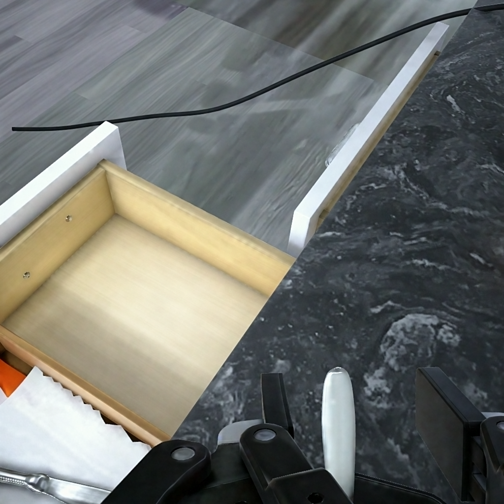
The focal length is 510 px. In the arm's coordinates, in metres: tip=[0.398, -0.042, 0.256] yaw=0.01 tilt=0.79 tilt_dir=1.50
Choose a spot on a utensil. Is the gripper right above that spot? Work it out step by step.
Utensil: at (344, 438)
Going straight down, the gripper lands at: (286, 502)
Offset right in the picture: about 0.010 m
Offset up in the picture: about 0.003 m
Picture right, in the arm's axes = (cos(yaw), sin(yaw)) = (cos(0.01), sin(0.01)) = (1.000, 0.010)
Picture up, in the arm's axes = (-sin(yaw), cos(yaw)) = (-0.010, 1.000)
Move = offset right * picture right + offset up * picture up = 0.010 * (1.000, 0.010) + 0.003 * (-0.010, 1.000) = (0.010, 0.003) m
Goal = tip + move = (0.398, -0.042) + (0.010, 0.003) = (0.408, -0.039) m
Distance to move = sqrt(0.010^2 + 0.003^2) = 0.010 m
Lined up (within 0.02 m)? 0.010 < 0.02, so yes
